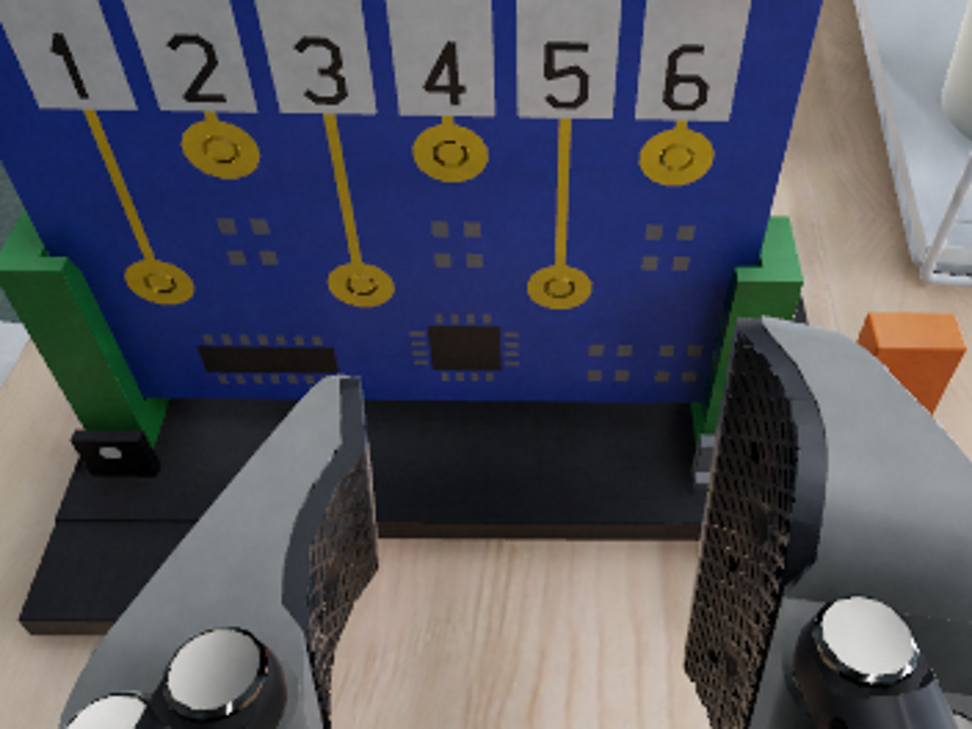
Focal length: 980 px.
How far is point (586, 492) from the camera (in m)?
0.30
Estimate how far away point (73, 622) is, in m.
0.27
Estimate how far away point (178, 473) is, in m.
0.30
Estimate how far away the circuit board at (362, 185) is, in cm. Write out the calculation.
Physical span ≈ 18.0 cm
Opposite edges: (8, 177), (775, 195)
Span in pixels = √((775 - 8)² + (195 - 177)²) = 767 px
Depth = focal length · physical span / span in pixels = 980 · 18.0 / 767 = 23.0 cm
